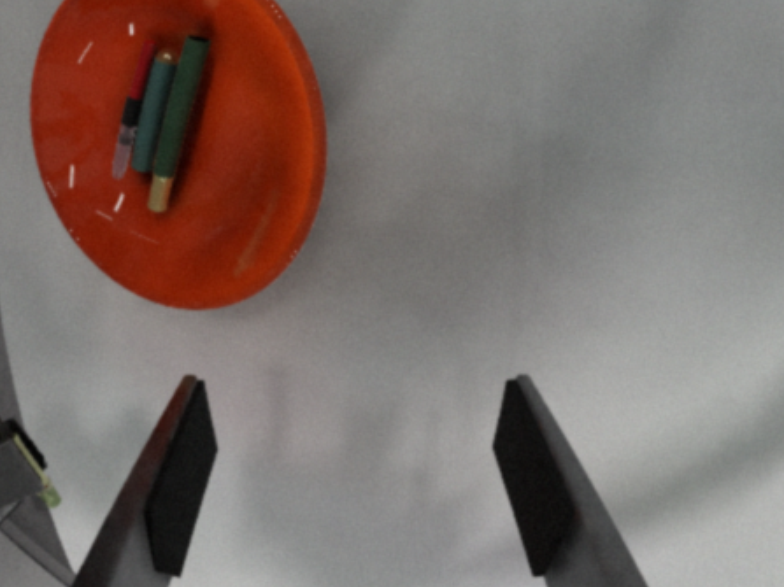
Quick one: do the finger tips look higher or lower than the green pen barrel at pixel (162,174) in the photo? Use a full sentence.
In the photo, the finger tips appear lower than the green pen barrel at pixel (162,174).
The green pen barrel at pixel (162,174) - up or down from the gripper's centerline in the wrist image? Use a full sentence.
Per the wrist feed, pointing the jaws at the green pen barrel at pixel (162,174) needs a move up.
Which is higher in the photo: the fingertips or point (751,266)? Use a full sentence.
Point (751,266) is higher in the photo.
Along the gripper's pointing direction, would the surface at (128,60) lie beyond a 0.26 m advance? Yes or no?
No
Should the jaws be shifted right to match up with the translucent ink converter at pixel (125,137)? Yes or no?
No
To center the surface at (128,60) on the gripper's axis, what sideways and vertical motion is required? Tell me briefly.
Go 0.106 m left and 0.108 m up.
